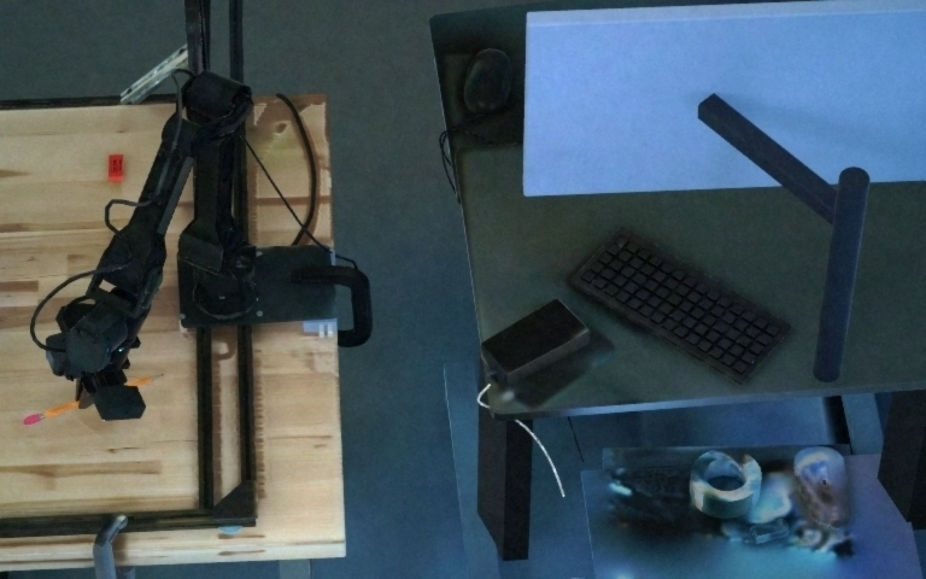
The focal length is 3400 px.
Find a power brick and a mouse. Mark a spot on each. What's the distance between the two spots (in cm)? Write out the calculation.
Power brick: at (540, 329), depth ≈ 448.5 cm
Mouse: at (491, 98), depth ≈ 483.7 cm
Difference across the image ≈ 33.1 cm
Depth difference = 483.7 - 448.5 = 35.2 cm
Total distance = √(difference across the image² + depth difference²) = √(33.1² + 35.2²) = 48.3 cm
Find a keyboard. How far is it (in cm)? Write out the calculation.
Location: (711, 334)
Opposite edges: (596, 253), (766, 355)
Size in pixels = √((766 - 596)² + (355 - 253)²) = 198 px
Real size ≈ 27.5 cm
Depth = focal length × real size / size in pixels = 3400 × 27.5 / 198 = 472.2 cm
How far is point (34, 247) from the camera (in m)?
4.791
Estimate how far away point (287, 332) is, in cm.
470.1
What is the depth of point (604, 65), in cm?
429.0
